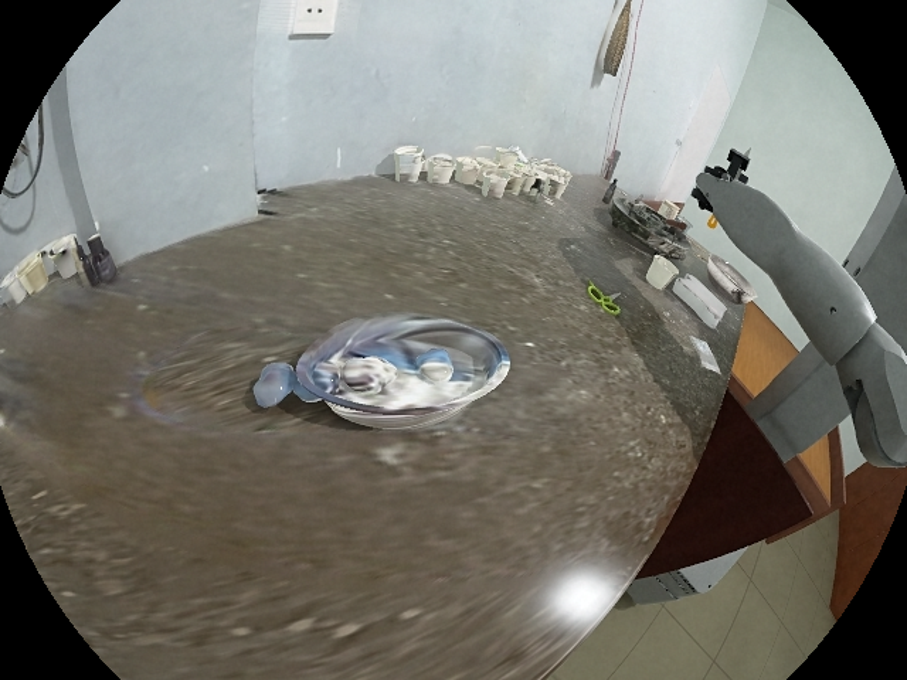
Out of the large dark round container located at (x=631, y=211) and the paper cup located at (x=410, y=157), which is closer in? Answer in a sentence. Of the large dark round container located at (x=631, y=211) and the paper cup located at (x=410, y=157), the one in front from the camera's view is the paper cup.
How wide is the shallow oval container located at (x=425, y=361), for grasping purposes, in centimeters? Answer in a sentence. The physical width of the shallow oval container located at (x=425, y=361) comes out to 9.4 centimeters.
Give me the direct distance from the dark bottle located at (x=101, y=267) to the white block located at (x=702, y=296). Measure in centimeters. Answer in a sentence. The actual distance between the dark bottle located at (x=101, y=267) and the white block located at (x=702, y=296) is close to 102.3 centimeters.
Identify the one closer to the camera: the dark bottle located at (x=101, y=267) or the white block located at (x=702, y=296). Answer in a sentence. When the dark bottle located at (x=101, y=267) and the white block located at (x=702, y=296) are compared by distance to the camera, the closer is the dark bottle.
